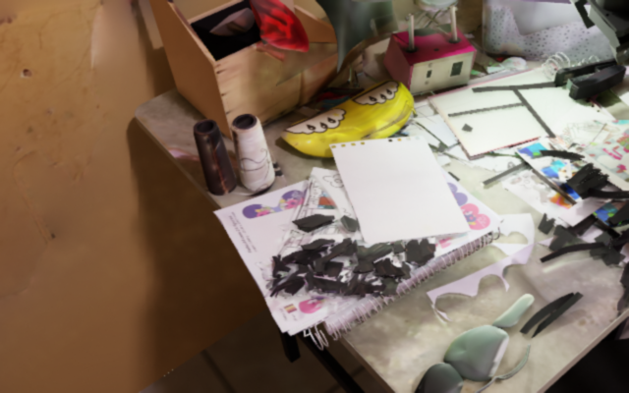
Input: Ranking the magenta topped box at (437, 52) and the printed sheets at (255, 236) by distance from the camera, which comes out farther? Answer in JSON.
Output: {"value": "magenta topped box"}
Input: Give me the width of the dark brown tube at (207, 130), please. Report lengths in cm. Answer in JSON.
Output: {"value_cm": 3.9}
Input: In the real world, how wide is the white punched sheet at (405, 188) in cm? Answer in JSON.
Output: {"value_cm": 13.7}
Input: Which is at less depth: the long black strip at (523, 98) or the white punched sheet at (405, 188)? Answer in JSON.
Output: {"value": "white punched sheet"}
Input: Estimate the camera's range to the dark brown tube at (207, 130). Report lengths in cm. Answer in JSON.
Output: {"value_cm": 86.0}
